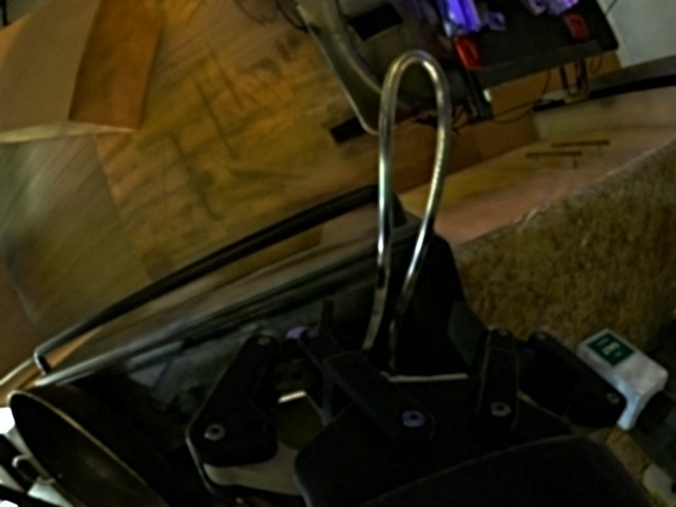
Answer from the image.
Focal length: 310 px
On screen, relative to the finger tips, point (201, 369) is lower.
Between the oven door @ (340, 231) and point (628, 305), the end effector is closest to the oven door @ (340, 231).
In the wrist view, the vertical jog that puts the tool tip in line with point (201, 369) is 0.13 m down.
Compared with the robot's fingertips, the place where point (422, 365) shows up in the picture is lower.
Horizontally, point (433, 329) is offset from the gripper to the right.
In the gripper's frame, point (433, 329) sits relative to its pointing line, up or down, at 0.07 m down.
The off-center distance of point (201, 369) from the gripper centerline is 0.18 m to the left.
